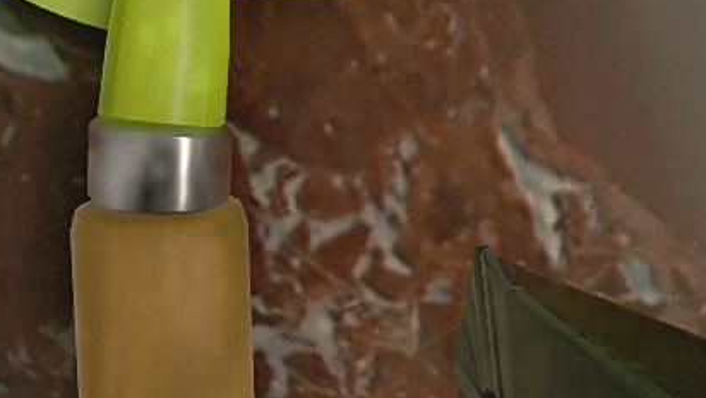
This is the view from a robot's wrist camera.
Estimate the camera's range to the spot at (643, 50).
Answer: 5.1 inches
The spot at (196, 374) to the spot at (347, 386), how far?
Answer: 1.3 inches
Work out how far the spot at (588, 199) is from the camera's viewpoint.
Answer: 5.2 inches
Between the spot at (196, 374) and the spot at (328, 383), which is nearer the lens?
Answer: the spot at (196, 374)
